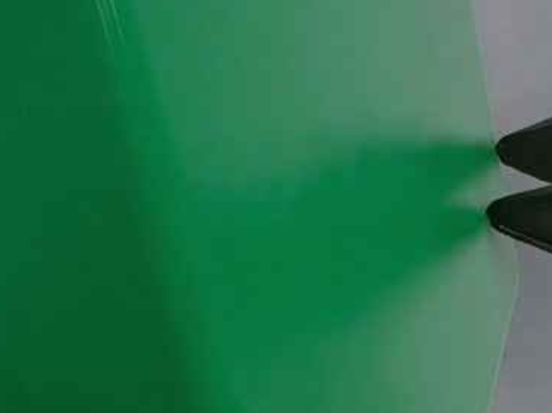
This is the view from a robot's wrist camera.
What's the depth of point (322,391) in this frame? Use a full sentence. The estimated depth of point (322,391) from the camera is 21.4 cm.
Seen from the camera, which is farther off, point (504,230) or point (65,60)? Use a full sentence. In this photo, of point (504,230) and point (65,60), the more distant one is point (504,230).
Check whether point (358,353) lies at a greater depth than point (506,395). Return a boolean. False
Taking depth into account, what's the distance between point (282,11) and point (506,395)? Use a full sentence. The Euclidean distance from point (282,11) to point (506,395) measures 47.3 cm.
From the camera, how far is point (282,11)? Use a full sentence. The camera depth at point (282,11) is 22.2 cm.
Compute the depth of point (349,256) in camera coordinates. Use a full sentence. Point (349,256) lies at roughly 24.5 cm from the camera.
